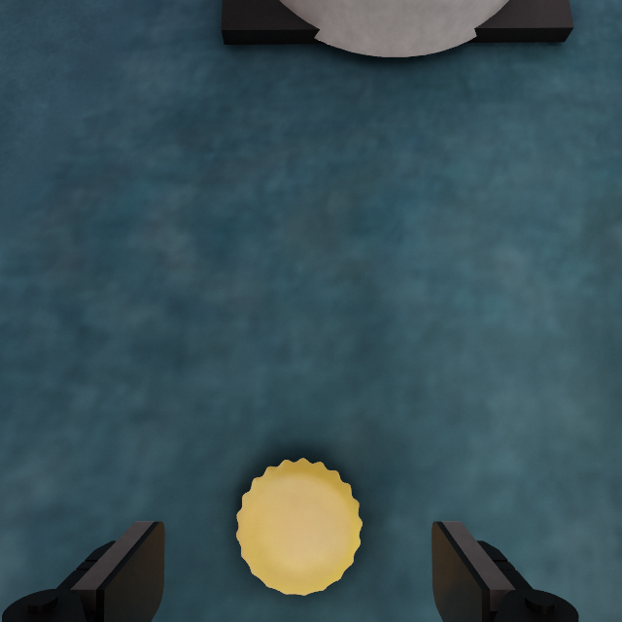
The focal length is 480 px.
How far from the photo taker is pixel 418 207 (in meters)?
0.218

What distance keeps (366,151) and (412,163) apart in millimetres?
22

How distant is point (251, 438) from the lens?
19.1 cm

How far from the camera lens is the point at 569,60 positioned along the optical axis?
23.9 cm

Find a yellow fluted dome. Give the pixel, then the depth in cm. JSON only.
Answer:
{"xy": [303, 549], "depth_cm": 16.0}

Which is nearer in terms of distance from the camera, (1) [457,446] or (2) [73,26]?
(1) [457,446]

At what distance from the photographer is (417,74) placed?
237 mm

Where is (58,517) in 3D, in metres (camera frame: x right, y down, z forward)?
(-0.097, 0.079, 0.184)

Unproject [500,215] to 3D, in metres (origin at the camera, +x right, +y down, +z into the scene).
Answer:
(0.086, -0.044, 0.217)

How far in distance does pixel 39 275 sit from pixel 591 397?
0.240 m

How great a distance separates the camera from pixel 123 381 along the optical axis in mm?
197

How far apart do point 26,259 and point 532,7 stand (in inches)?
10.48

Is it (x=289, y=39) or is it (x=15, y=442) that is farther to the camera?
(x=289, y=39)

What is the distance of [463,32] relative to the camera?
0.752 ft

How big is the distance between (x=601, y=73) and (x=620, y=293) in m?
0.115

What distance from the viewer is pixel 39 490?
0.186 metres

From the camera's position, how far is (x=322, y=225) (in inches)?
8.48

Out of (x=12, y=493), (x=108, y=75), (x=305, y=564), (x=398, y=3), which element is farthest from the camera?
(x=108, y=75)
